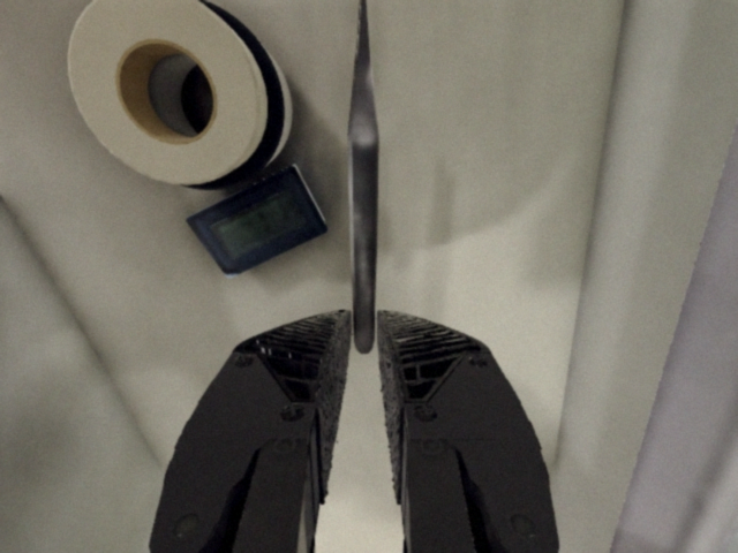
depth of the dark blue digital meter @ (249, 213): 142mm
Euclidean distance pixel (0, 143) to the dark blue digital meter @ (249, 213): 99mm
straight-line distance the cream tape roll @ (102, 62) to the metal tweezers @ (366, 114): 69mm
the metal tweezers @ (366, 114) camera depth: 104mm
the cream tape roll @ (102, 62) camera range: 88mm
